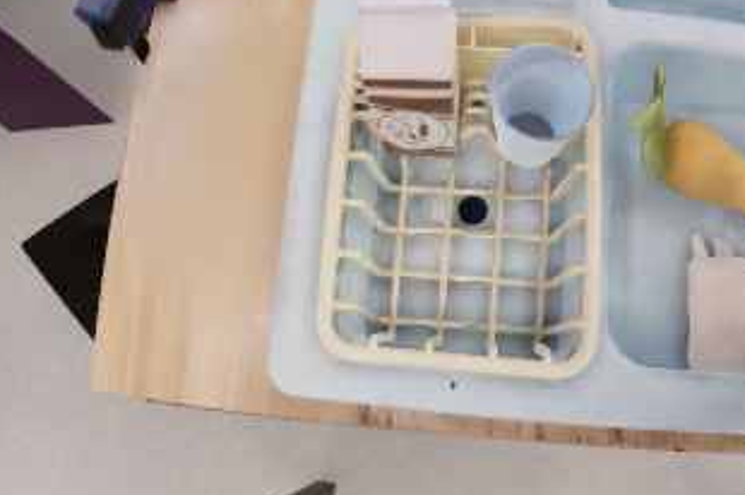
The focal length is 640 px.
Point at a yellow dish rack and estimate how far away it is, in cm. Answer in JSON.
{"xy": [501, 32], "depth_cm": 30.9}
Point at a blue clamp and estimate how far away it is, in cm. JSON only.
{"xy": [99, 6], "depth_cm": 38.0}
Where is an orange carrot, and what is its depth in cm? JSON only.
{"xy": [695, 174], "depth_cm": 29.4}
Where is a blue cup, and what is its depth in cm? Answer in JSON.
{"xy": [544, 121], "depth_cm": 32.6}
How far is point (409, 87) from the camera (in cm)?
26.6
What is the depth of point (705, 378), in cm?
27.2
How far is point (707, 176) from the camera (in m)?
0.294
